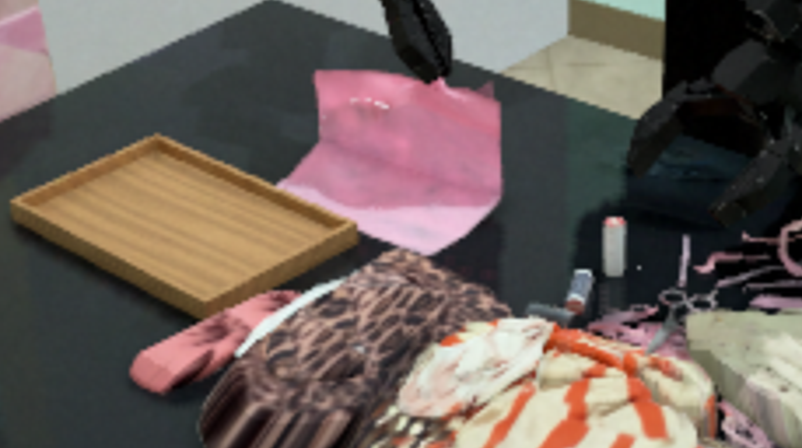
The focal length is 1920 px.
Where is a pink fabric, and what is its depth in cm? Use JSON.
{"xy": [429, 141], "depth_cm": 212.7}
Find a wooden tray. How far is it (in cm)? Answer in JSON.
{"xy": [299, 253], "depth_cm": 202.6}
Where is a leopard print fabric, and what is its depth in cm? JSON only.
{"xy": [306, 365], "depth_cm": 180.7}
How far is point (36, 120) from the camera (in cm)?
242.6
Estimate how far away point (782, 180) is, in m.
1.70
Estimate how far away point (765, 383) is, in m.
1.73
